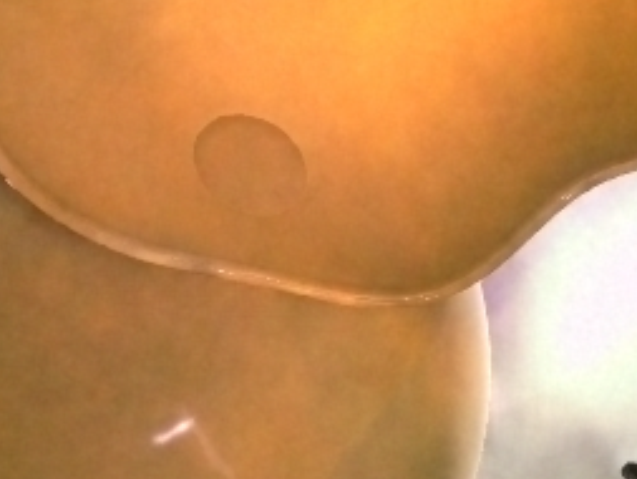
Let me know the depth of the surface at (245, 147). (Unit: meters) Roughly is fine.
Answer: 0.13
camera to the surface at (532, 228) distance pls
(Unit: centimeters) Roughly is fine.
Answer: 12
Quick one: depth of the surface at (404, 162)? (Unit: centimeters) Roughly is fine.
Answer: 13
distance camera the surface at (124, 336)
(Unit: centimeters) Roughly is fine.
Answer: 12
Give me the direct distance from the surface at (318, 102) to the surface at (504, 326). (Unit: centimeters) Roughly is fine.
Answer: 3
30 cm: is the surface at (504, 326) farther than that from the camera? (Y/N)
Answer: N
